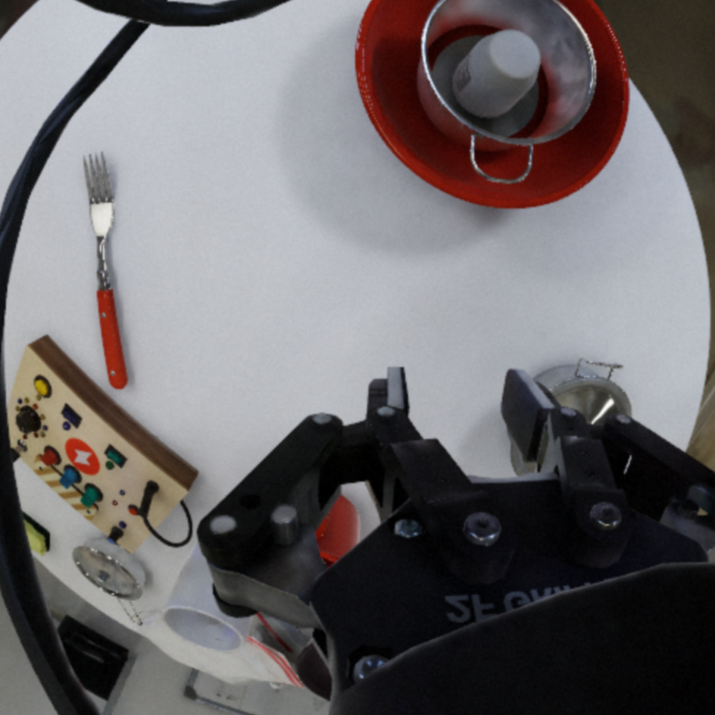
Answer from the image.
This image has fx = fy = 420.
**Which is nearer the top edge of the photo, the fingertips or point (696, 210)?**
Point (696, 210).

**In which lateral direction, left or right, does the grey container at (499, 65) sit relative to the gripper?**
right

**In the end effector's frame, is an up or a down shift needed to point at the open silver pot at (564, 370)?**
down

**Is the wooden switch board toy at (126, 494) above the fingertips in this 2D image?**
No.

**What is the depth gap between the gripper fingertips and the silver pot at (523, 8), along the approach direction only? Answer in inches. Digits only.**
2.9

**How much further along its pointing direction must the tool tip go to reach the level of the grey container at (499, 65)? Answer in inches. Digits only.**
1.8

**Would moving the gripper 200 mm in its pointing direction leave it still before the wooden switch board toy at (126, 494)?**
No.

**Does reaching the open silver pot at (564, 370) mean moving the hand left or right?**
right

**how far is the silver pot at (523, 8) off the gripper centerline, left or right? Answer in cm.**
right by 5.3

